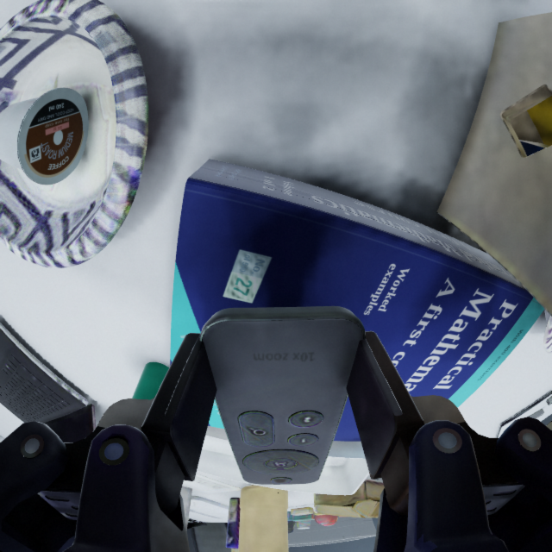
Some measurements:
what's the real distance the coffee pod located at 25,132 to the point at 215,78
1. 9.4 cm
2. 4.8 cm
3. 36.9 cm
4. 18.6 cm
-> 1.
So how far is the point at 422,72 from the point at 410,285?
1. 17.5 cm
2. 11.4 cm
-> 2.
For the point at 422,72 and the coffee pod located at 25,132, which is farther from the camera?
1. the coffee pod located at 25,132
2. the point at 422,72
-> 2.
